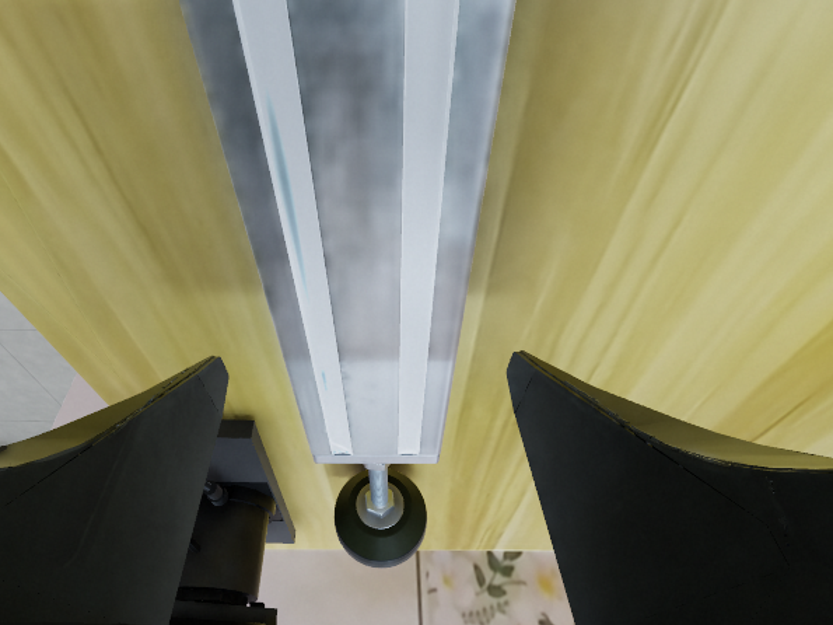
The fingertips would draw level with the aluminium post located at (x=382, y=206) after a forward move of 0.4 inches.
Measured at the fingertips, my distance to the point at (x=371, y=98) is 2.8 inches.
